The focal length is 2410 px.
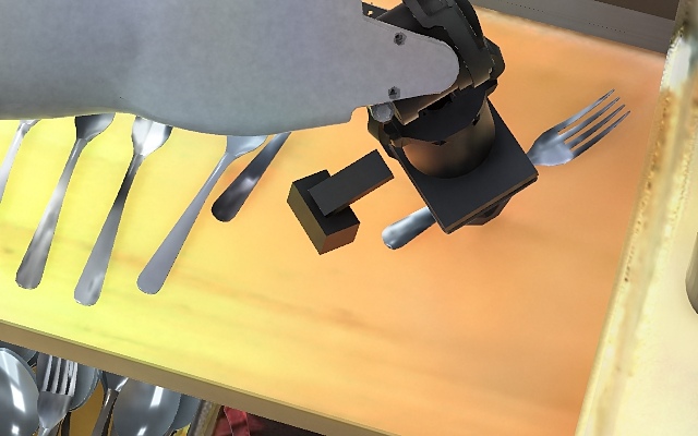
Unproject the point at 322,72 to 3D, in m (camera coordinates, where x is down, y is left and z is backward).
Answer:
(-0.078, 0.014, -1.295)

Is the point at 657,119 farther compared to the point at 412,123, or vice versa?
the point at 657,119

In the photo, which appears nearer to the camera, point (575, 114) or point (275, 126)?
point (275, 126)

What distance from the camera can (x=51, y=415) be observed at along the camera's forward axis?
1718 millimetres

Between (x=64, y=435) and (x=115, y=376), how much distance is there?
55 millimetres

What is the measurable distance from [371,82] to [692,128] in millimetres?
334

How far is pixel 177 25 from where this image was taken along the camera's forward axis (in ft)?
4.19

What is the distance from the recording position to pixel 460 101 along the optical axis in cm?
139.3

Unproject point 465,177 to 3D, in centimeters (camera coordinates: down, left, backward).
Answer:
(-2.5, -7.0, -144.7)

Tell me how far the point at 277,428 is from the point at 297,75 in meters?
0.46

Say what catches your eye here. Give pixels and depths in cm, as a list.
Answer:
- fork (551, 156): 156.0 cm

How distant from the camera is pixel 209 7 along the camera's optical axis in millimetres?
1276

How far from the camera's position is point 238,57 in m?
1.28

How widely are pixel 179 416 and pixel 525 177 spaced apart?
40.5 centimetres

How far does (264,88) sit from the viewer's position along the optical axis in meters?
1.29

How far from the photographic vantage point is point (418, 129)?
139.2 centimetres

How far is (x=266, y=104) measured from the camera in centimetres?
129.4
